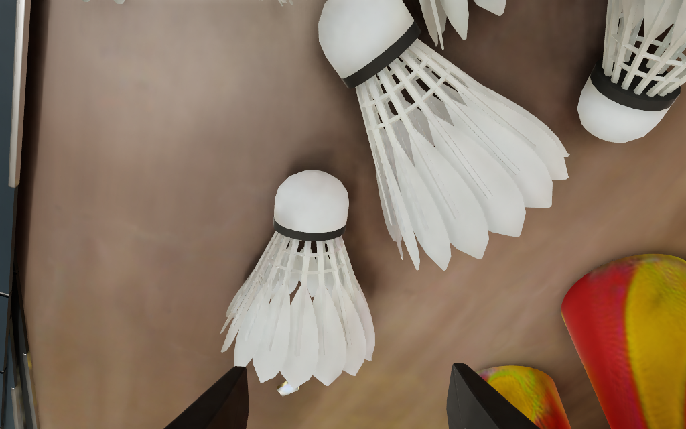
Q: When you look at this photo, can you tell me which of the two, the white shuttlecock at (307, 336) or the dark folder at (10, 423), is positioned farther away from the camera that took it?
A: The dark folder.
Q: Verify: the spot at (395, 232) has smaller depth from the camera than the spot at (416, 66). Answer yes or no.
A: No
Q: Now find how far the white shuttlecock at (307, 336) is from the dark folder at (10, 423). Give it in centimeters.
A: Looks like 24.3 centimeters.
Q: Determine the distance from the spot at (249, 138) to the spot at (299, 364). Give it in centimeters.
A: 8.8 centimeters
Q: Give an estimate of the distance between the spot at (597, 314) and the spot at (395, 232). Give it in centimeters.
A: They're about 10.8 centimeters apart.
